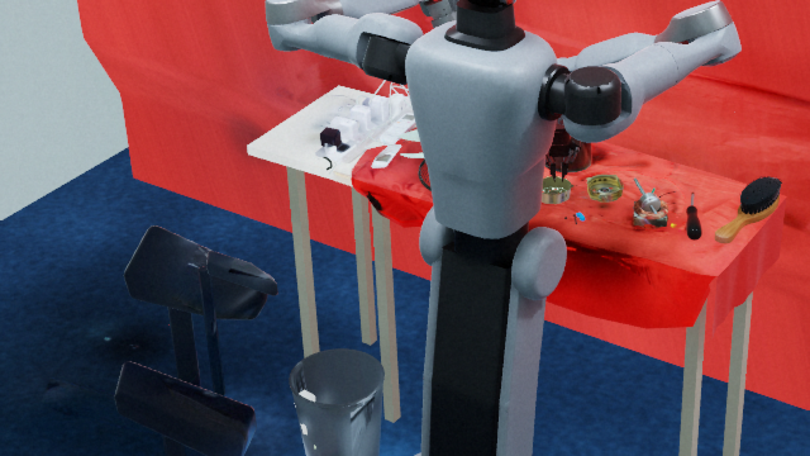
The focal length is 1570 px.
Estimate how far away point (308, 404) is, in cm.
374.7
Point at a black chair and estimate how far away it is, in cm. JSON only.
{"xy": [209, 421], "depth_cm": 381.5}
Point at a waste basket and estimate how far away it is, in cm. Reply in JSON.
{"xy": [322, 390], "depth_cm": 394.9}
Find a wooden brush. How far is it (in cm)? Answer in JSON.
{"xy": [763, 194], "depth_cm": 338.8}
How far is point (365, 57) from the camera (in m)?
3.021
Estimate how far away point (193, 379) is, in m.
4.196
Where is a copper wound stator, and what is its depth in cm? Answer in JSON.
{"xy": [656, 219], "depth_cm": 336.4}
